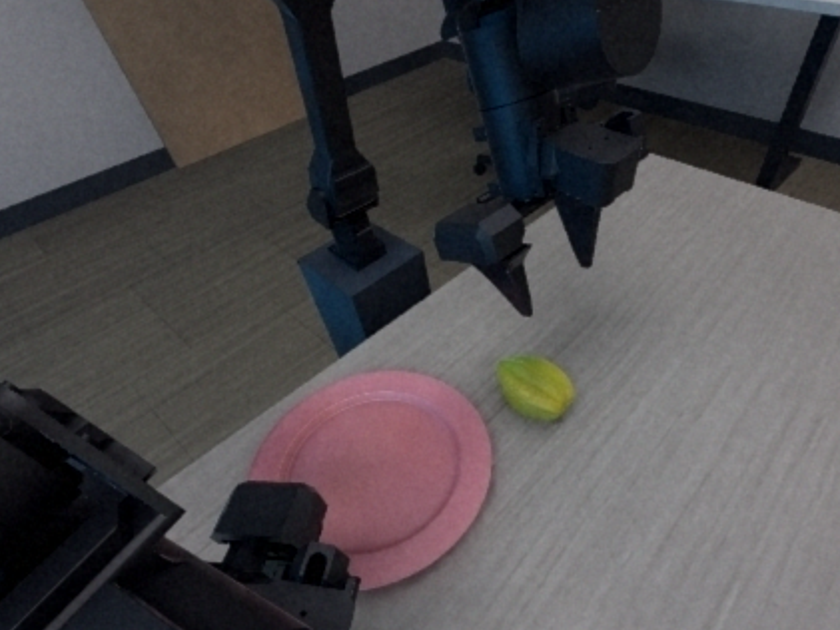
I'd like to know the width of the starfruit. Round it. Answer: 8 cm
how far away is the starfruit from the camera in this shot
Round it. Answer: 51 cm
